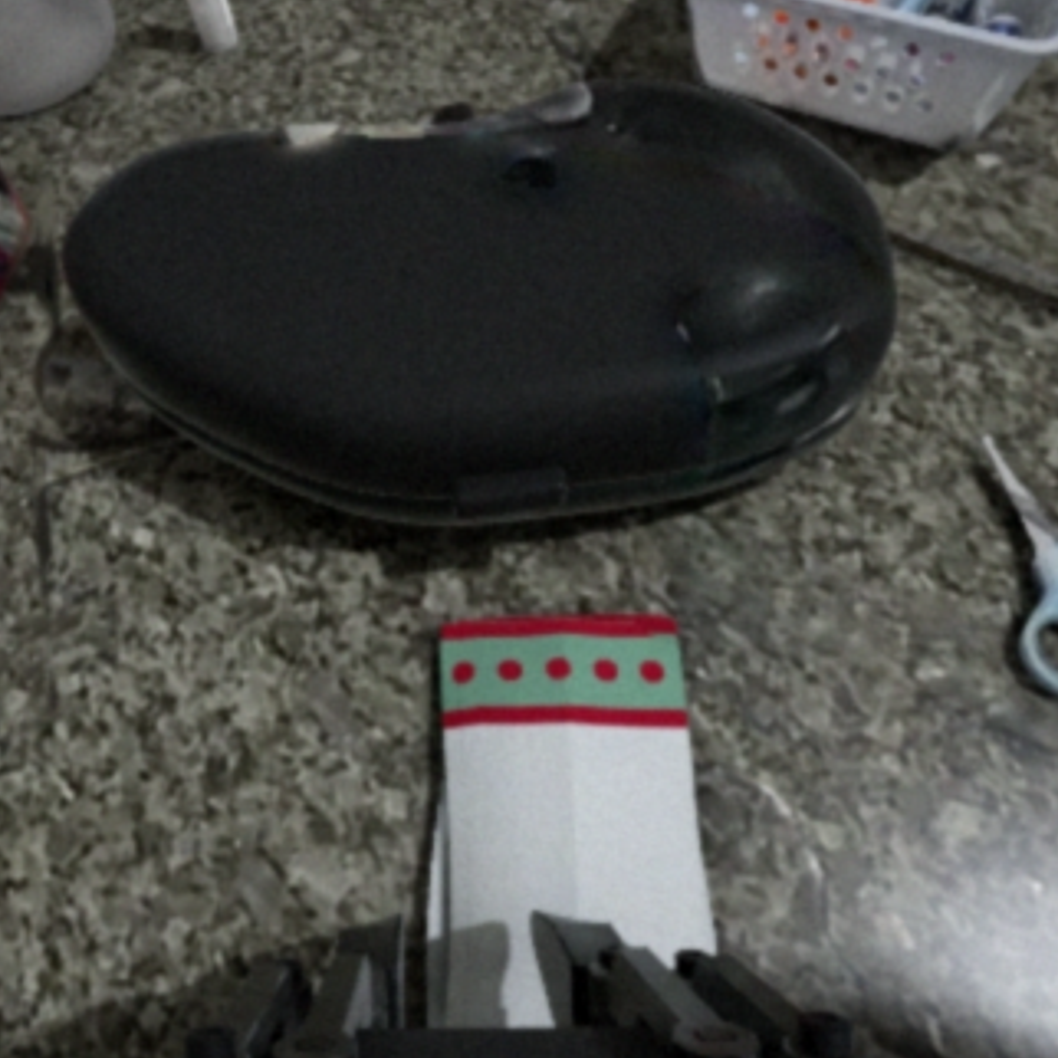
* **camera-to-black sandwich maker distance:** 25.2 cm
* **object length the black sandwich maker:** 24.0 cm
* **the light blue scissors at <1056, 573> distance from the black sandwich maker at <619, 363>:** 15.6 cm
